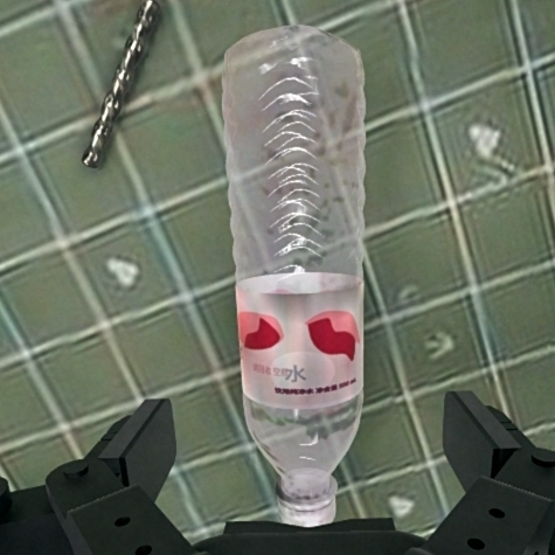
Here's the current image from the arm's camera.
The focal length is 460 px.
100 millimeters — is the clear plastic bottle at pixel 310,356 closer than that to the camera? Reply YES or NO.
NO
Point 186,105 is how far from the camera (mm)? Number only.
239
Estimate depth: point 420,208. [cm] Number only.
23.9
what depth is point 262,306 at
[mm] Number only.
194
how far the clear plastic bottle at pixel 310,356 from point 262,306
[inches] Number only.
1.2
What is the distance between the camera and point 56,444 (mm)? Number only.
271
